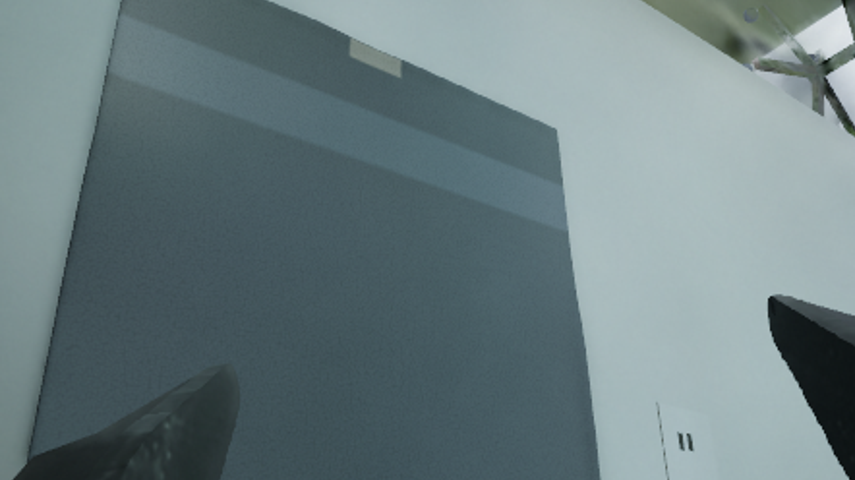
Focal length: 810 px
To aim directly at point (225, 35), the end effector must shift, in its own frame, up.
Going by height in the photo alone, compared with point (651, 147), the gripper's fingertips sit lower.
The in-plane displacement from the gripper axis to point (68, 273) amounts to 7.7 inches to the left and 2.9 inches down.
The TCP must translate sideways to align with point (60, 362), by 7.5 inches to the left.
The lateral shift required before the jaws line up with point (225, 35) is 6.0 inches to the left.
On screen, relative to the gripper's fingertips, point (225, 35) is higher.
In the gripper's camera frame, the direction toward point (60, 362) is down.
